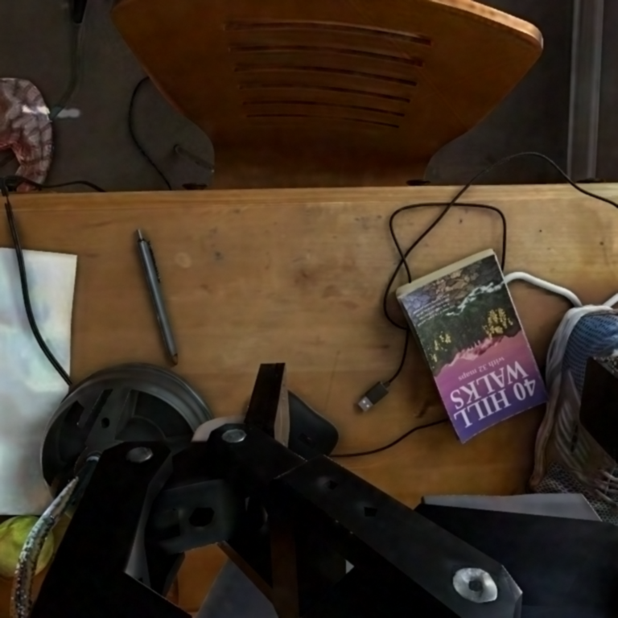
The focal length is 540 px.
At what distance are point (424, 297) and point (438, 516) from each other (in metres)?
0.462

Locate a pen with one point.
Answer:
(146, 250)

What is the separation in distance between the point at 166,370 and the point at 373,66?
0.396 m

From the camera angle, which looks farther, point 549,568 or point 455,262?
point 455,262

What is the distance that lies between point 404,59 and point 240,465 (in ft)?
1.869

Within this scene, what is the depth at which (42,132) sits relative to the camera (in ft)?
3.934

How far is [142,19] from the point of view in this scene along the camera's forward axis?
509mm

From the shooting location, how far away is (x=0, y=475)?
56.2 centimetres

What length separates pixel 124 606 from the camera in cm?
7.2

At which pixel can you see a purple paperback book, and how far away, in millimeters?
(485, 339), 554 millimeters

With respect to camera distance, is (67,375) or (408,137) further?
(408,137)

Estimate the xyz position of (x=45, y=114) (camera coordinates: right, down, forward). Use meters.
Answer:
(-0.587, -0.433, 1.204)

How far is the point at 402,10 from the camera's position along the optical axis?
49.2 centimetres

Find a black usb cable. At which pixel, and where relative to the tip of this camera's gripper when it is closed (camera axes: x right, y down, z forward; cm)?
(365, 405), offset (2.4, 8.3, 40.5)

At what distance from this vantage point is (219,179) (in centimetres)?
89.0

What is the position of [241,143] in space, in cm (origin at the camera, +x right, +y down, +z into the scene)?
(-10.5, -25.7, 84.2)

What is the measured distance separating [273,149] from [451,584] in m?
0.836

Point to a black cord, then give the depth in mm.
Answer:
[12, 228], 536 mm

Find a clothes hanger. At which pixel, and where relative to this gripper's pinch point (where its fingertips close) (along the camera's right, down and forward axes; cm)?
(570,296), offset (23.9, -3.3, 40.1)

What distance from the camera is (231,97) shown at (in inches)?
26.50

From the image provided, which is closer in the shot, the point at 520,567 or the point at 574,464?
the point at 520,567

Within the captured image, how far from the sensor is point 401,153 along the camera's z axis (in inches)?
32.84
